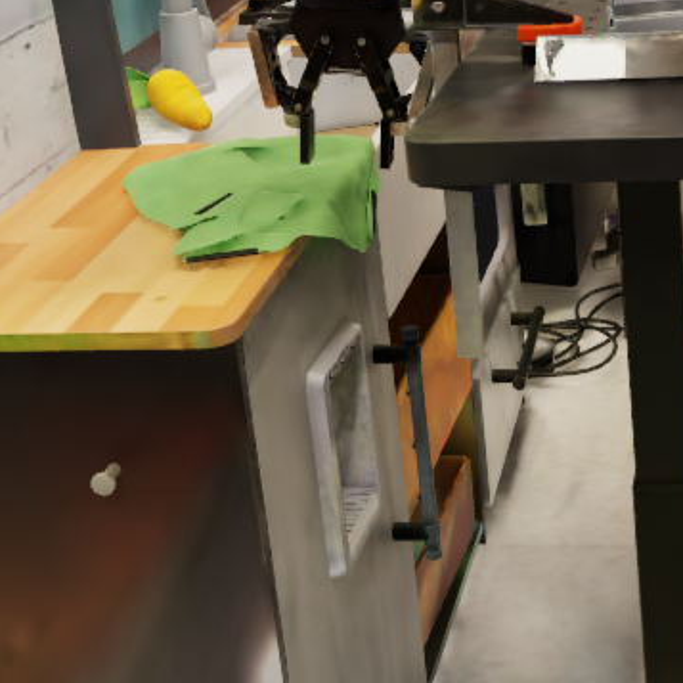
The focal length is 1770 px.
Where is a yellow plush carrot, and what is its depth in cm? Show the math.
Pixel: (182, 110)
Edge pixels: (161, 116), (177, 71)
Size in the image = √((177 − 161)² + (116 − 71)²) = 48 px
Physical size ≈ 4.3 cm
Depth = focal length × physical size ÷ size in the image = 1770 × 4.3 ÷ 48 = 158.6 cm
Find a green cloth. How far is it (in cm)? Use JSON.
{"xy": [286, 201], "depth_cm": 127.1}
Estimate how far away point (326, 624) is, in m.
1.318
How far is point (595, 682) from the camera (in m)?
1.690
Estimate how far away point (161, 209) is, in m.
1.289
